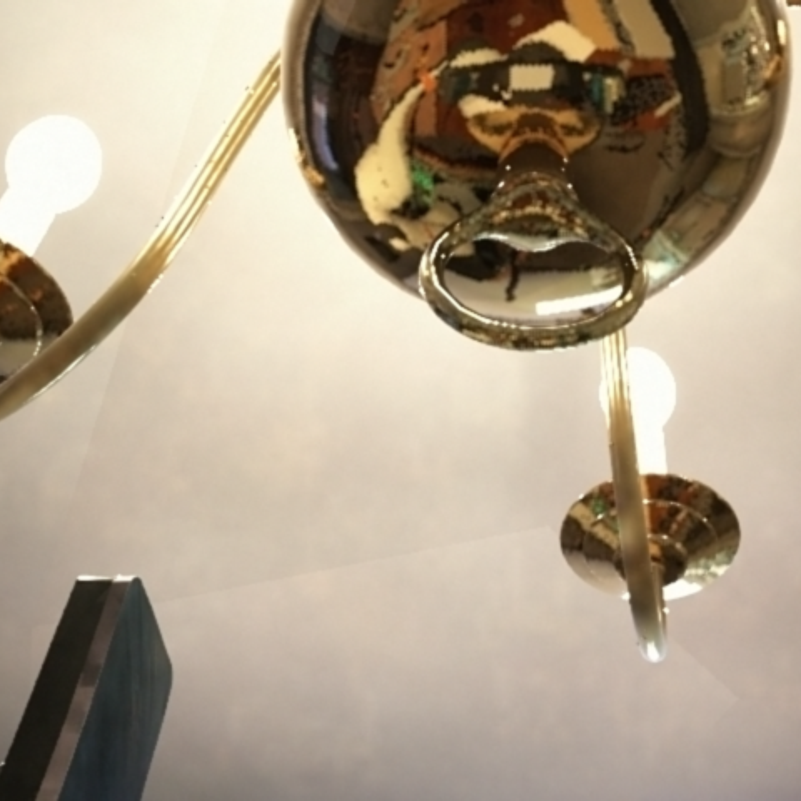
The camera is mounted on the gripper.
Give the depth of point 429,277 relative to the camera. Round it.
roughly 0.17m
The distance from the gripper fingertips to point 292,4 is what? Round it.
roughly 0.13m
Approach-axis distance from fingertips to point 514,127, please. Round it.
roughly 0.10m
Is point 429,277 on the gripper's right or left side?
left
